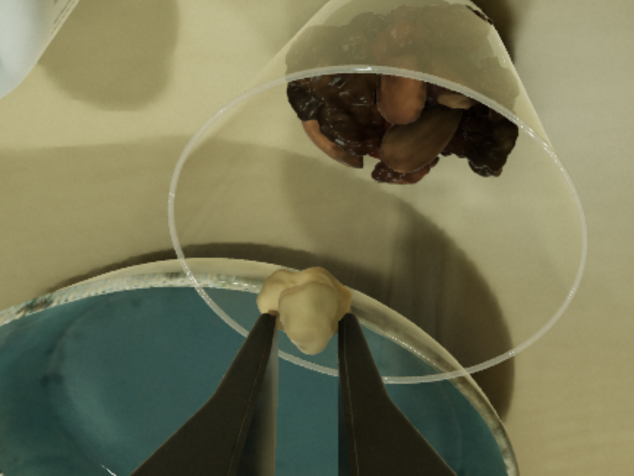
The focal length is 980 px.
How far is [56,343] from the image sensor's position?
13.07 inches

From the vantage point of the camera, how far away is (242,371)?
14.9 cm

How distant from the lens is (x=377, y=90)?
246mm

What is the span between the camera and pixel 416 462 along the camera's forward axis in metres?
0.127

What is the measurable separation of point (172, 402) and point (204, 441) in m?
0.221

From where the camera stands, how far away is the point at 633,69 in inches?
9.64

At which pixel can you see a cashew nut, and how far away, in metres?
(311, 290), 0.159 metres

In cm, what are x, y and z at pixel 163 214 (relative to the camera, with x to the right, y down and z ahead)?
(-4.7, -0.7, 30.5)

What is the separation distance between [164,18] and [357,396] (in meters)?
0.147

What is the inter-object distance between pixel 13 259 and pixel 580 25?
198 mm

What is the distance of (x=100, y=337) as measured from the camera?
33.0cm

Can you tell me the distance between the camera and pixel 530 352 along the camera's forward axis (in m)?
0.321

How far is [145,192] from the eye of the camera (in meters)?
0.300

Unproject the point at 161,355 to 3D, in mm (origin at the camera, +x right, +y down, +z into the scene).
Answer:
(-52, 39, 331)

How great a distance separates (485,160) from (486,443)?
0.375ft
